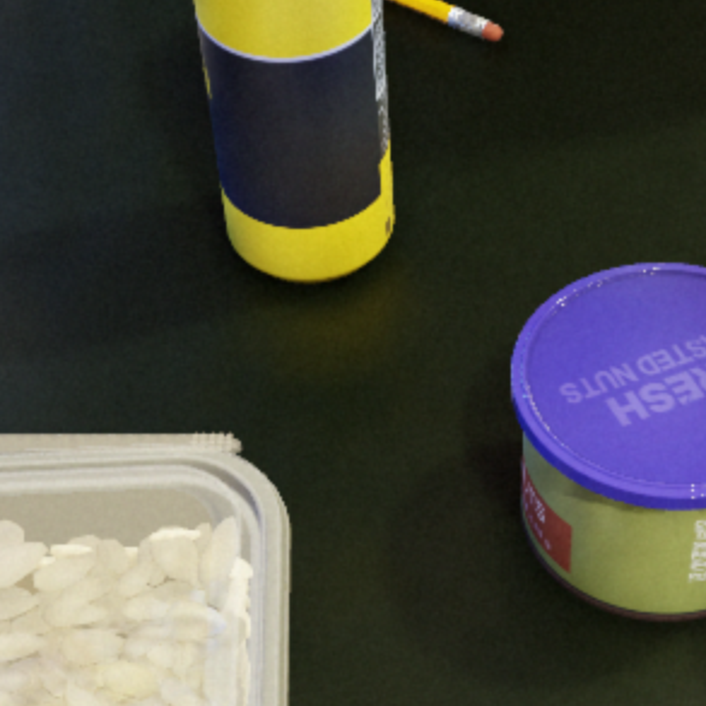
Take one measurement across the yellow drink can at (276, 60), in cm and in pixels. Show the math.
Real size ≈ 5.6 cm
Endpoints: (205, 65), (384, 55)
Size in pixels = √((384 − 205)² + (65 − 55)²) = 179 px
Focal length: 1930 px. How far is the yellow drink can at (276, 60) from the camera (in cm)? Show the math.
Depth = focal length × real size / size in pixels = 1930 × 5.6 / 179 = 60.4 cm
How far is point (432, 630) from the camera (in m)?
0.566
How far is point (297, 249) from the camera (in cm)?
64.4
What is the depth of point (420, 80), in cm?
73.5
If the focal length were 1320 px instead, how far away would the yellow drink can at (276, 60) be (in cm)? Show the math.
Depth = focal length × real size / size in pixels = 1320 × 5.6 / 179 = 41.3 cm
